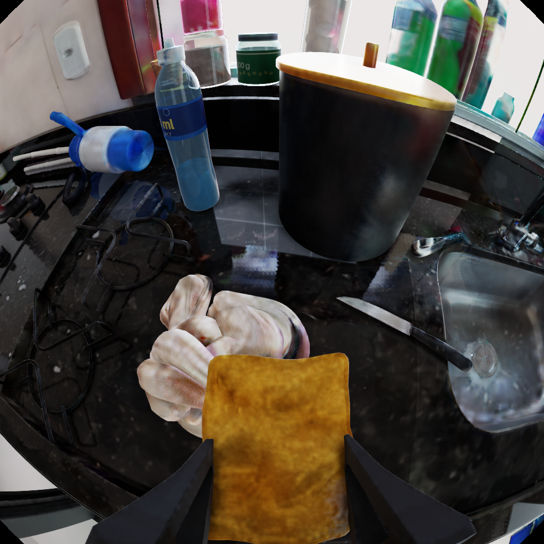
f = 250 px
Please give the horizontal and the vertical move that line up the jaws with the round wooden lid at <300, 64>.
2.2 centimeters right and 24.0 centimeters up
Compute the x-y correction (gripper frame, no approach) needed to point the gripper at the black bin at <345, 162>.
6.1 centimeters right and 14.9 centimeters up
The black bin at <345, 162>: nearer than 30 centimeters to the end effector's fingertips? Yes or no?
yes
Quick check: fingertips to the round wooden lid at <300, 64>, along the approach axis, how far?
13.1 centimeters
